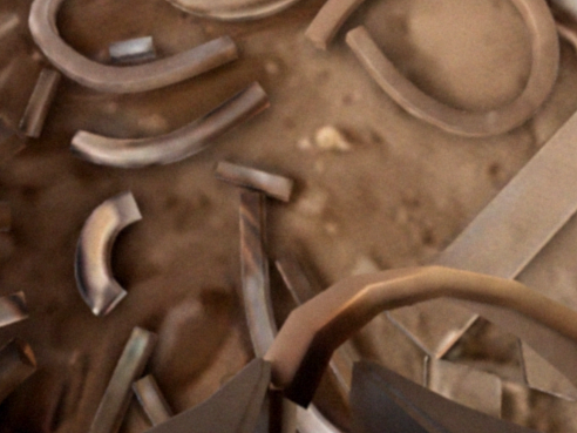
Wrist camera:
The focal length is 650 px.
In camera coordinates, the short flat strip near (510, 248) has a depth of 0.247 meters.
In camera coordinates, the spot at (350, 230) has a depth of 0.261 meters.
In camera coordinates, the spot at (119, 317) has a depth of 0.254 meters.
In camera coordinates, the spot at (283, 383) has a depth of 0.093 meters.
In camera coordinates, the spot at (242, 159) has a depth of 0.267 meters.
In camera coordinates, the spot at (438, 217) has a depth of 0.261 meters.
